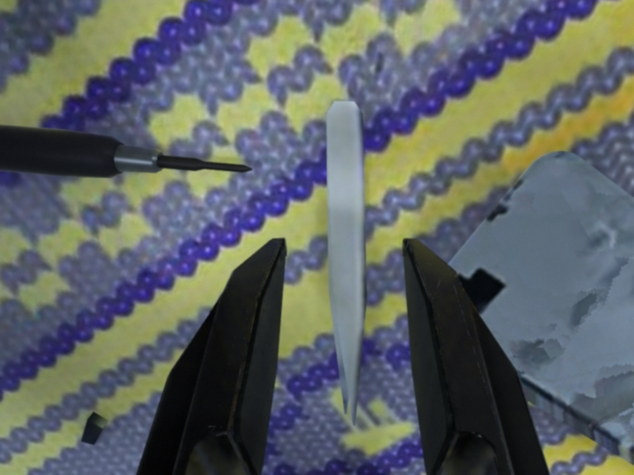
Query: Relative to where the hand is now, is the black screwdriver at pixel (19, 144) left or right?
Result: left
Query: how much further does the gripper need to advance to be level with the black screwdriver at pixel (19, 144)
Result: 2.4 centimetres
Query: Estimate the distance between the camera and the metal tweezers at pixel (347, 180).
Result: 13.2 centimetres
Query: To grab point (554, 226), do I steer left or right?
Result: right
